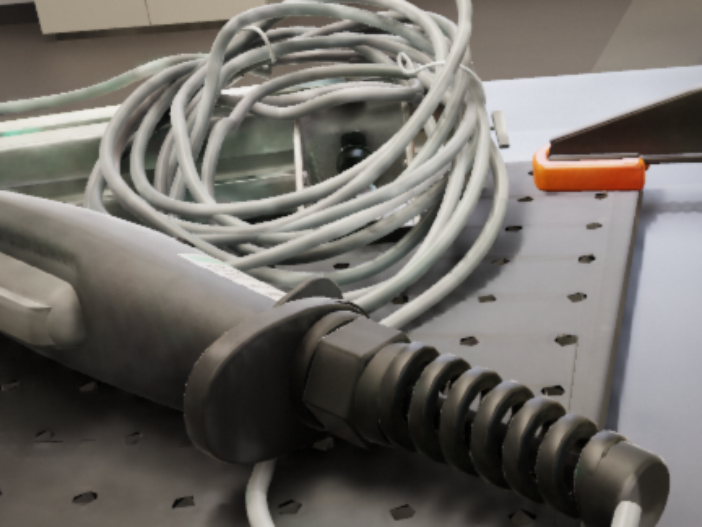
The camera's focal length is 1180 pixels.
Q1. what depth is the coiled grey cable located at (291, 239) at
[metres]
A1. 0.337 m.

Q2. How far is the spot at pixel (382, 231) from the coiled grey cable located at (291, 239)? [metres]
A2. 0.028 m.

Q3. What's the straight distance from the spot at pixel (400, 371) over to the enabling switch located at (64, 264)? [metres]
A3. 0.104 m.

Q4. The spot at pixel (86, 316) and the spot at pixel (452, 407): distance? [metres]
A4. 0.108 m.

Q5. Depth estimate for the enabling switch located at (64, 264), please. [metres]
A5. 0.301 m.

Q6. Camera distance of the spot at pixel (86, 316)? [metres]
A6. 0.295 m.

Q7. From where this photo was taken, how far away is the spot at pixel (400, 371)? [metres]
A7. 0.244 m.

